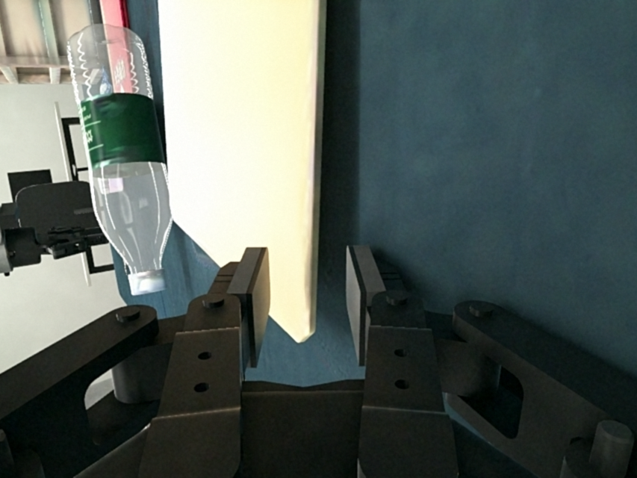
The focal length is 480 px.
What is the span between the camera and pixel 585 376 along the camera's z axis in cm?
8.7

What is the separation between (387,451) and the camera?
0.06 metres

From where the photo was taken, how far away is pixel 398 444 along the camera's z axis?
0.201ft

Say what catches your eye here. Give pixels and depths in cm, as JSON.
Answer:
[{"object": "clear water bottle", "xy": [103, 73], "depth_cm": 39.2}]

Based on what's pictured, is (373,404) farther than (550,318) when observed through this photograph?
No

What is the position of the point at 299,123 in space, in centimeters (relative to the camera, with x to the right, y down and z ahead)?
(-0.6, -3.8, 15.8)

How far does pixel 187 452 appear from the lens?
6.0 centimetres

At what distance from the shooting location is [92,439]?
3.92 inches

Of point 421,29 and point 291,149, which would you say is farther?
point 291,149

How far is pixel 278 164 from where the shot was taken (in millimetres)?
176

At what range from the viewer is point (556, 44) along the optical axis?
0.299 feet

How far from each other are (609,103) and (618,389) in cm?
4.9

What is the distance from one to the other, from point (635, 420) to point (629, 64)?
5.8 cm

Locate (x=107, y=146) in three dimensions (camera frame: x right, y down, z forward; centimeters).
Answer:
(-17.0, -7.4, 38.9)

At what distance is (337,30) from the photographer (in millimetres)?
156

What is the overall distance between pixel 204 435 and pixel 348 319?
0.12 metres

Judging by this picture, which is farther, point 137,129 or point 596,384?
point 137,129

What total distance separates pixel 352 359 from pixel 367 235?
53mm
